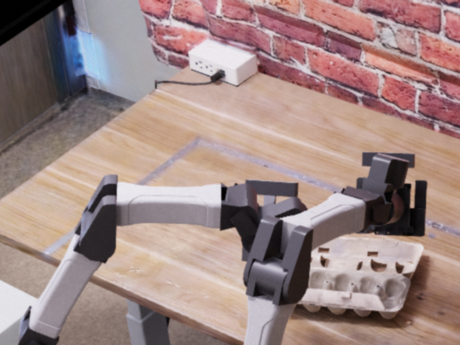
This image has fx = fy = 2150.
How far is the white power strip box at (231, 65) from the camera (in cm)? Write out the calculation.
Physical span: about 15.2 cm
Endpoints: (190, 51), (254, 73)
Span in the image = sqrt((254 - 190)^2 + (73 - 51)^2) = 68 px
Depth = focal length * physical span / span in the image = 2150 * 15.2 / 68 = 480.6 cm
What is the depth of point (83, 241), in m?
3.697
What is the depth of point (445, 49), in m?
4.284
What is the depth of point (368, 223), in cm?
367.8
